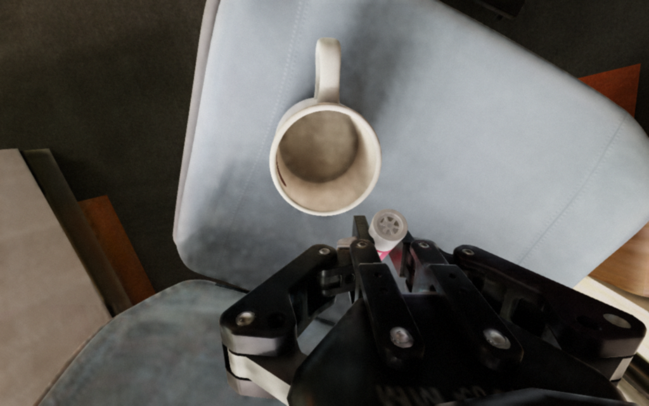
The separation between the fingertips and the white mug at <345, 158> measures 0.15 m.
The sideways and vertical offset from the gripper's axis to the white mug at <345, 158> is 0.01 m to the left and 0.02 m up.
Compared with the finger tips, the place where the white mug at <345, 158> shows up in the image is higher.
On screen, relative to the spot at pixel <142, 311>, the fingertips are higher.
